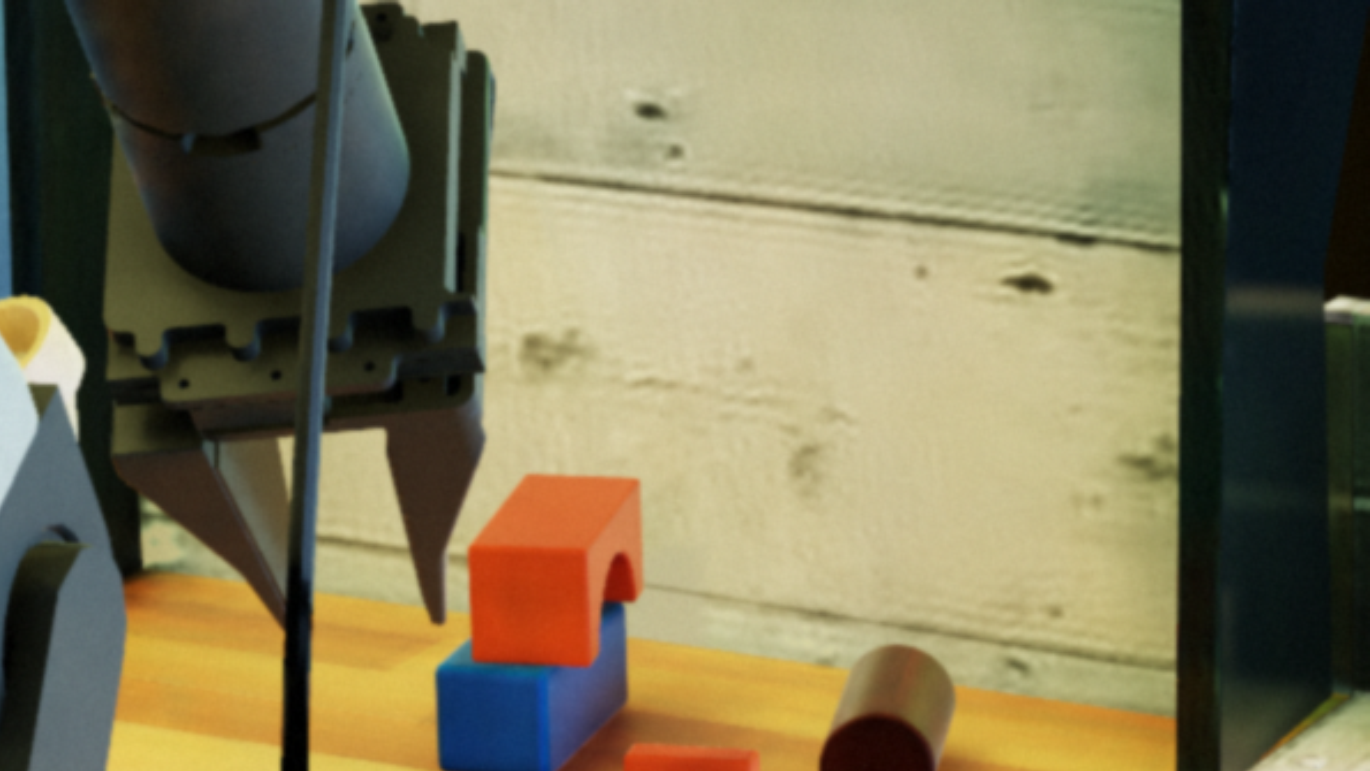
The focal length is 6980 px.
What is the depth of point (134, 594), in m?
1.850
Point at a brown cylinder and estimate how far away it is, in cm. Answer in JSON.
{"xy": [899, 691], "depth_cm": 166.4}
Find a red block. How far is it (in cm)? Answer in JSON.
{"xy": [546, 518], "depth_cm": 170.0}
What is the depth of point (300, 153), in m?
1.443
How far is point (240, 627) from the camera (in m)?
1.820
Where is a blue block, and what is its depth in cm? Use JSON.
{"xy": [505, 698], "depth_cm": 168.8}
